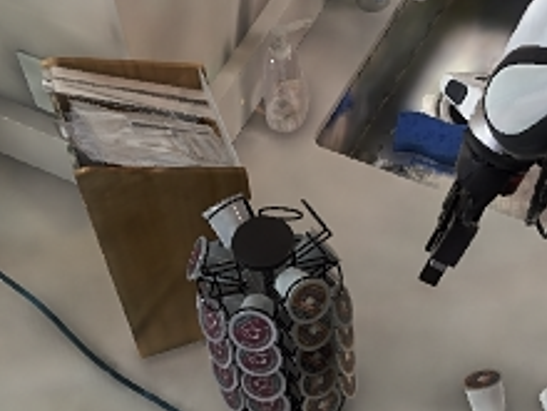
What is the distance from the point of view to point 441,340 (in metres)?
1.640

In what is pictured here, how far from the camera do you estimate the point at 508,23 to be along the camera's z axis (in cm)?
214.5

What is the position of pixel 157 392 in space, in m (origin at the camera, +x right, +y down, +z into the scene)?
(-0.147, 0.238, 1.632)

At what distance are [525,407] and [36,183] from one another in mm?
748

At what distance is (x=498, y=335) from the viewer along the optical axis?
5.372 ft

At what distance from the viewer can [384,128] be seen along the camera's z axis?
6.711ft

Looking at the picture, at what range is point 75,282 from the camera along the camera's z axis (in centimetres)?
173.9

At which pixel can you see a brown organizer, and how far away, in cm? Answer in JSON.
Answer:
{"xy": [147, 257], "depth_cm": 148.4}

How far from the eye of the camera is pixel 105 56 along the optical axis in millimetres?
1575

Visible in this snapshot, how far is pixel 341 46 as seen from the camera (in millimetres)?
1932

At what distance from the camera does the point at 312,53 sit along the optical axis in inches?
75.97

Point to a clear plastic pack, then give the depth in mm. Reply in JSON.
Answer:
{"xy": [135, 140], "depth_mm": 1384}

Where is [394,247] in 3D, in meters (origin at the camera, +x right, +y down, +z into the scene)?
(0.157, 0.057, 1.725)
